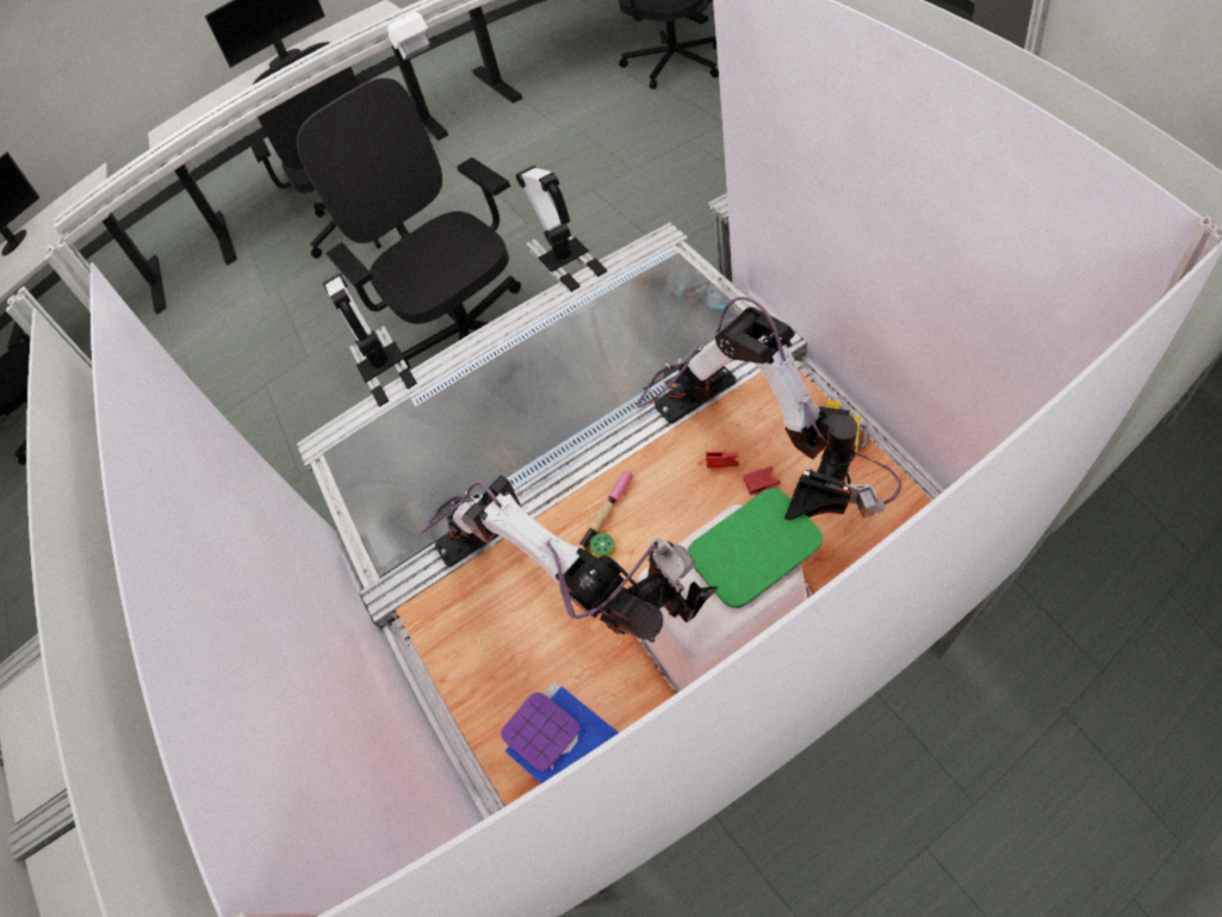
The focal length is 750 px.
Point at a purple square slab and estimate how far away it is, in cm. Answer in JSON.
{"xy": [533, 742], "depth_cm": 129.7}
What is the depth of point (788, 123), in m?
1.370
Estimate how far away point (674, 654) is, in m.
1.342
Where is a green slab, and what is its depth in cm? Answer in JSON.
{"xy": [751, 557], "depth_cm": 136.3}
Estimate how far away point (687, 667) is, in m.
1.323
